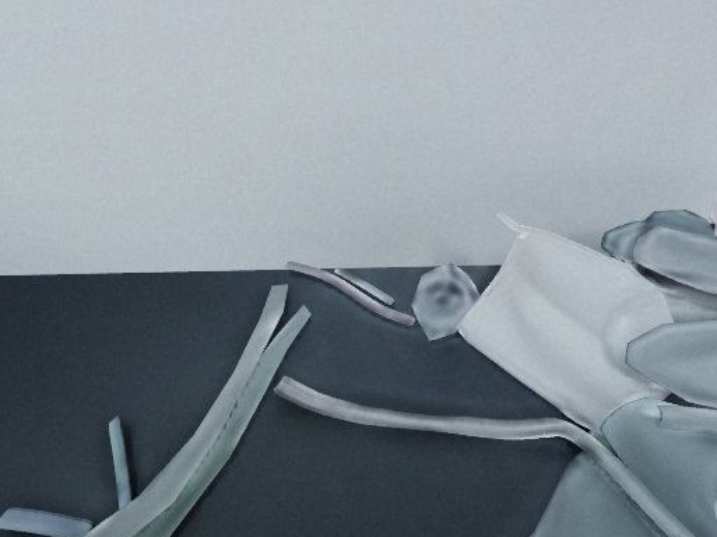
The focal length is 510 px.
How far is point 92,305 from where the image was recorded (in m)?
0.242

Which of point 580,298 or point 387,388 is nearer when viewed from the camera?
point 387,388

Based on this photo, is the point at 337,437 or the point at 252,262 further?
the point at 252,262

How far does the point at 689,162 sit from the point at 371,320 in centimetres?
53.3

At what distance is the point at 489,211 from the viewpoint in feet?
1.821

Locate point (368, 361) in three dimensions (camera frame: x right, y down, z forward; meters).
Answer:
(0.005, 0.045, 0.248)

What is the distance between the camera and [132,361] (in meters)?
0.218

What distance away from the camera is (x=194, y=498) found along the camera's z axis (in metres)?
0.171

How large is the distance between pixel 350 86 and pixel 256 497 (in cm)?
33.9

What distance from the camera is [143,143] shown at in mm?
400

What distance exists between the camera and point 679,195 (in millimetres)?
638

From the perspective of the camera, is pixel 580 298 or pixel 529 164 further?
pixel 529 164

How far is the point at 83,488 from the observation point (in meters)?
0.169

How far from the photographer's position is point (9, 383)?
197 millimetres

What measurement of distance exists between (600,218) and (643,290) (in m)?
0.350

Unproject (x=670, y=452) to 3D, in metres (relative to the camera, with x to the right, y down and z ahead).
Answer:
(0.123, 0.073, 0.203)

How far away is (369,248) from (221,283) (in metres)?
0.271

